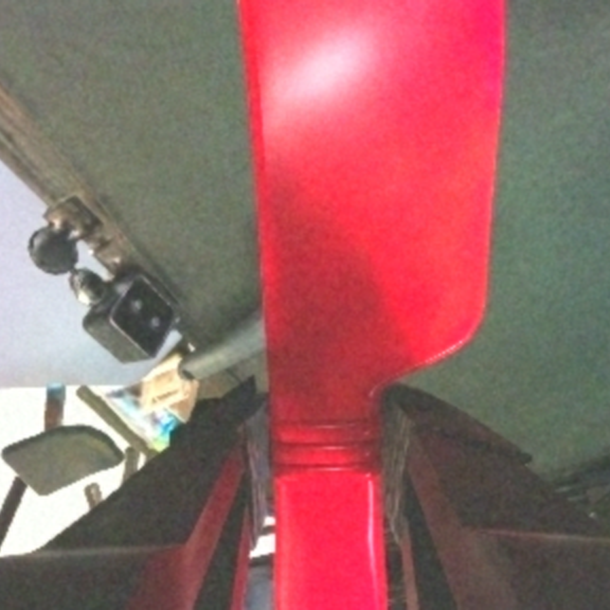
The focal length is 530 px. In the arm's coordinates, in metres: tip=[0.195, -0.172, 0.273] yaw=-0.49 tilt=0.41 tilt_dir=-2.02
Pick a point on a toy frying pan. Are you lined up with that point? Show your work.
Toy frying pan: at (229, 344)
Where the gripper would land: (319, 67)
Gap right in the picture ≈ -0.064 m
Gap up in the picture ≈ -0.173 m
Picture right, in the arm's axes = (cos(yaw), sin(yaw)) = (cos(-0.49), sin(-0.49)) = (0.882, -0.471)
Picture up, in the arm's axes = (-sin(yaw), cos(yaw)) = (0.471, 0.882)
Move = gap right · picture right + gap up · picture up = -0.064 · (0.882, -0.471) + (-0.173) · (0.471, 0.882) = (-0.138, -0.122) m
Goal = tip + move = (0.195, -0.172) + (-0.138, -0.122) = (0.057, -0.294) m
Distance to move = √((-0.138)² + (-0.122)²) = 0.184 m
Lined up (within 0.02 m)? 0.184 ≥ 0.02, so no
